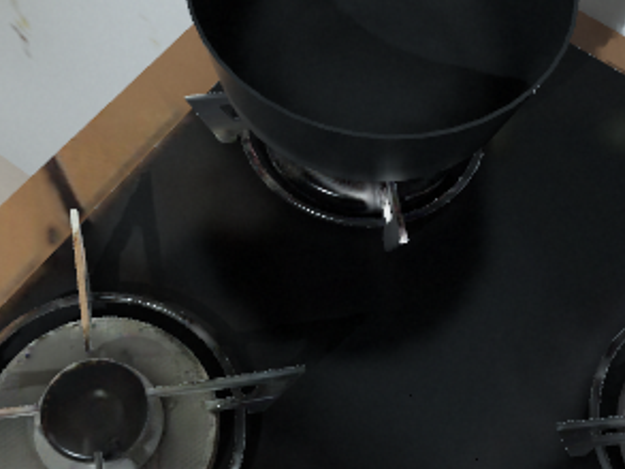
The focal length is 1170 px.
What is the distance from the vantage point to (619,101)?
0.708 m

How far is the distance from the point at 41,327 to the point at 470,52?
0.908 feet

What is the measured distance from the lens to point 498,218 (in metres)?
0.666

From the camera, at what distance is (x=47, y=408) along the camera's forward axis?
563 millimetres

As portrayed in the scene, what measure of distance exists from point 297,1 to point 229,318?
0.184 meters

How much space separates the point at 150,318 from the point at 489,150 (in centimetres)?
22.0

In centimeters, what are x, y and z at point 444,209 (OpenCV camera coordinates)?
(7.5, -1.4, 66.7)

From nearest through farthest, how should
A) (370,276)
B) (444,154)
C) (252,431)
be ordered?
(444,154)
(252,431)
(370,276)

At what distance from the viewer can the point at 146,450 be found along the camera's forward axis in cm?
57.3

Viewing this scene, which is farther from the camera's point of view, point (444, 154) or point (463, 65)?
point (463, 65)

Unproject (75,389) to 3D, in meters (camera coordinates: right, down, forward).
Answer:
(-0.113, 0.073, 0.568)

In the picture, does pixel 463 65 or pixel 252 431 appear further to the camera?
pixel 463 65

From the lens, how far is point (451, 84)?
0.644m

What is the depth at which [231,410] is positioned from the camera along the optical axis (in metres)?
0.608

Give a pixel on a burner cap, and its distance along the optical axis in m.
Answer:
(88, 425), 0.559 m

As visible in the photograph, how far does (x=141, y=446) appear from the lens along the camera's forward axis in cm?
57.1

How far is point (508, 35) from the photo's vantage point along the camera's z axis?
64.0cm

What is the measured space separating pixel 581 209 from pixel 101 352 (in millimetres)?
280
